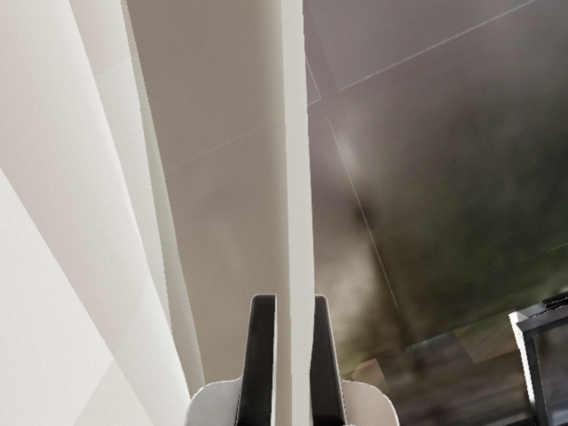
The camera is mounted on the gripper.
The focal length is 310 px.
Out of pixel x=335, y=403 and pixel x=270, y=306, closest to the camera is pixel x=335, y=403.
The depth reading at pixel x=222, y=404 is 69 mm.
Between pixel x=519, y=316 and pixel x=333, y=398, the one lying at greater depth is pixel x=519, y=316.
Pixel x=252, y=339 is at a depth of 80 mm.
